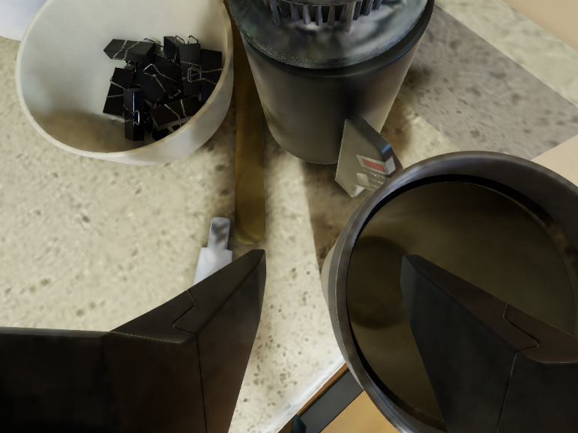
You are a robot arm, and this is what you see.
Between the binder clip seen at <160, 81> and the small angular box seen at <364, 158>, the one that comes first in depth is the small angular box.
Between the spot at <526, 51> and the spot at <537, 294>, the one that comes first in depth is the spot at <537, 294>.
Between the spot at <345, 166> and the spot at <346, 145>, the one that comes first in depth is the spot at <346, 145>.
Between the spot at <508, 428> and the spot at <152, 110>, the one that comes first in depth is the spot at <508, 428>.
Between the small angular box seen at <364, 158> and the binder clip seen at <160, 81>, the distance is 19.8 centimetres.
The spot at <255, 331> lies at roughly 9.8 centimetres from the camera.
